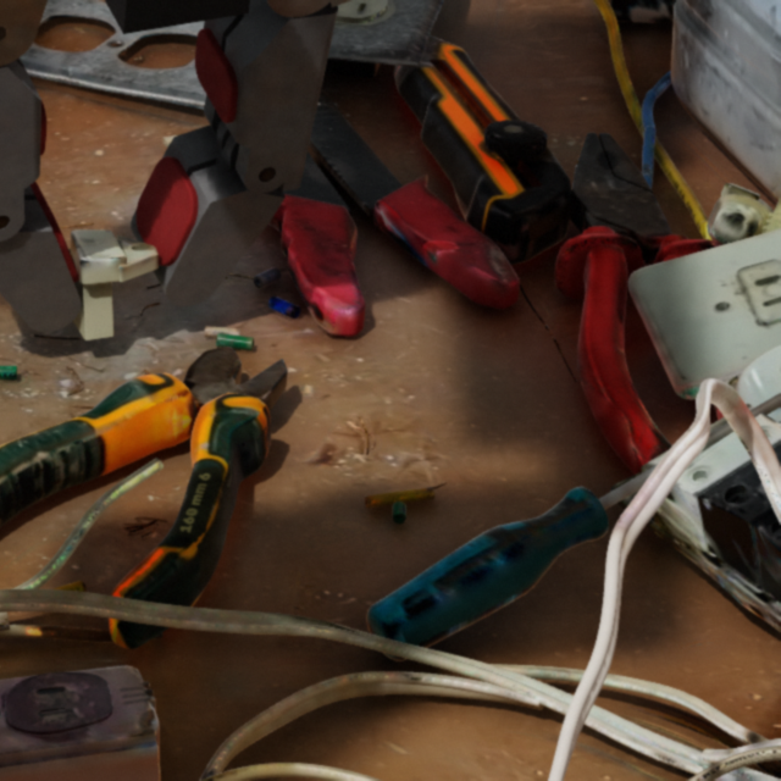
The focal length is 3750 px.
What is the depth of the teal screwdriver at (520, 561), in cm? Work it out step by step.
Physical span ≈ 2.0 cm
Edge pixels: (499, 526), (535, 585)
Apparent span = √((535 - 499)² + (585 - 526)²) = 69 px
Depth = focal length × physical span / apparent span = 3750 × 2.0 / 69 = 108.7 cm
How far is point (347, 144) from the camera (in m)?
1.361
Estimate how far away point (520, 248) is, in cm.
129.2
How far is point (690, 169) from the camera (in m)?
1.365
